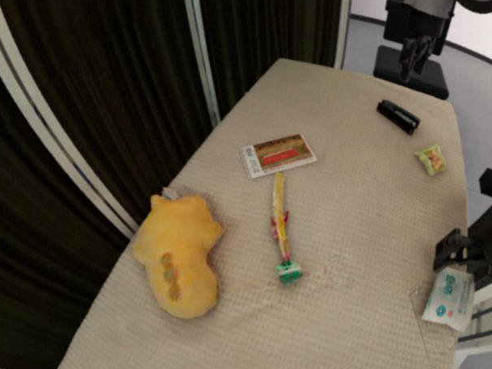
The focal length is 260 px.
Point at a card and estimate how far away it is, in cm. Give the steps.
Location: (271, 159)
Edges: (247, 163), (309, 147)
Apparent size = sqrt((309 - 247)^2 + (163 - 147)^2) = 64 px
Actual size: about 13.8 cm
Distance from the camera = focal length * actual size / apparent size = 260 * 13.8 / 64 = 56.1 cm
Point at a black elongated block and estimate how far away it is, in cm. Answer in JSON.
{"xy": [403, 115], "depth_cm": 58.9}
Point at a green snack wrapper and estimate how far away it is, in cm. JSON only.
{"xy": [439, 165], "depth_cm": 49.1}
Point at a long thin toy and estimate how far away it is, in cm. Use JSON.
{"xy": [285, 274], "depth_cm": 35.6}
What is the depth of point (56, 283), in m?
0.472
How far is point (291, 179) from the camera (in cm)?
50.3
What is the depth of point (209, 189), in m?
0.494
